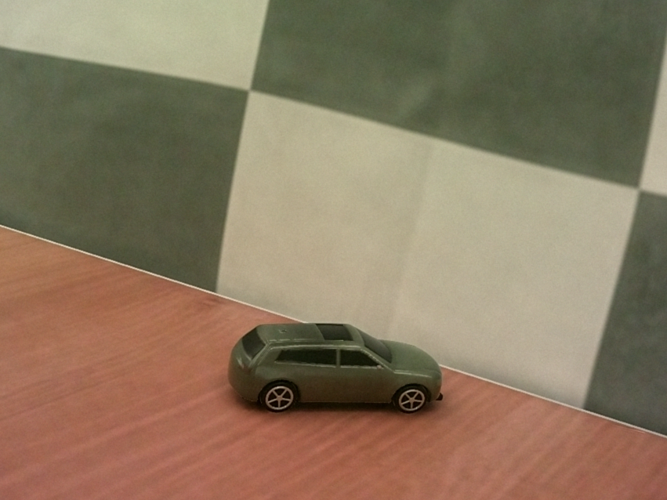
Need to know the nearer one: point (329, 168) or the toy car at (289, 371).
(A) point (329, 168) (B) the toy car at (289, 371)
B
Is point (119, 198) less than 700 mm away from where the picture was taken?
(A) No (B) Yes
B
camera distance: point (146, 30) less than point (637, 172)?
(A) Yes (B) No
B
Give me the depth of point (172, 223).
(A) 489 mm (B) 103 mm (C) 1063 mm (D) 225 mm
A
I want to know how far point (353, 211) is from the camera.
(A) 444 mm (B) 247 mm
A
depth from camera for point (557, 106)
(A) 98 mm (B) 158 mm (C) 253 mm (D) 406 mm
D
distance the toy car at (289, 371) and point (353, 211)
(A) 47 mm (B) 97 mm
B
